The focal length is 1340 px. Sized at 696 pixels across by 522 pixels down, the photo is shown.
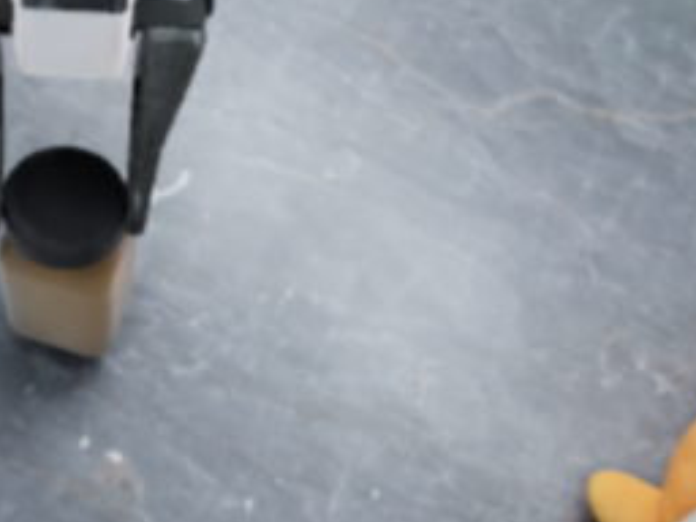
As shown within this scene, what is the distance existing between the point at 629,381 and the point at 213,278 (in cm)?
19.2

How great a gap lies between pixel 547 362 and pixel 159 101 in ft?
0.782

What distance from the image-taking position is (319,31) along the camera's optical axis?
2.251 feet

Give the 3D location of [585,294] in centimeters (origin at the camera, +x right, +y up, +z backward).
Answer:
(10.9, -1.6, -63.5)

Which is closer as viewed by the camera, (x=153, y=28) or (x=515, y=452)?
(x=153, y=28)

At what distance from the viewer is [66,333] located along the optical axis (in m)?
0.537

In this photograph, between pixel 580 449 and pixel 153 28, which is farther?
pixel 580 449

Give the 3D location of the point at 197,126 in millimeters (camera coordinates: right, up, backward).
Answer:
(-72, 65, -641)

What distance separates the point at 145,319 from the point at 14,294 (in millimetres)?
82

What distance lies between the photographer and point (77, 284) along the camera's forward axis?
0.490 m

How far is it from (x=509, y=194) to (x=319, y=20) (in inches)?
5.27

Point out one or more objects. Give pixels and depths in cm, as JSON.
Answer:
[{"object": "spice jar", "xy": [63, 191], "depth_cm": 47.8}]

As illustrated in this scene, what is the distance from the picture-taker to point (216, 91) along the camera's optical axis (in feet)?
2.147

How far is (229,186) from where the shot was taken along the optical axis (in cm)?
62.7

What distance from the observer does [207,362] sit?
0.578 meters

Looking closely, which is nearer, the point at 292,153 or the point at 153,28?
the point at 153,28

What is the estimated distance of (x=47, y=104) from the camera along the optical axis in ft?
2.071

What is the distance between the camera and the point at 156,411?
562 mm
